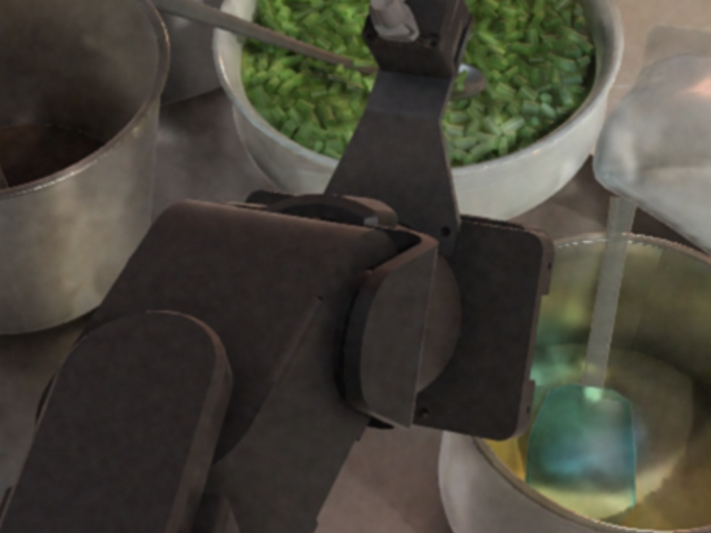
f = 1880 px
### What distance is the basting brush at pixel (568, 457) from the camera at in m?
~0.701 m

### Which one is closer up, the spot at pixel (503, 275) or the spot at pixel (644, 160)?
the spot at pixel (503, 275)

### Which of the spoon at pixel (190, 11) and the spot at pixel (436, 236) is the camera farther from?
the spoon at pixel (190, 11)

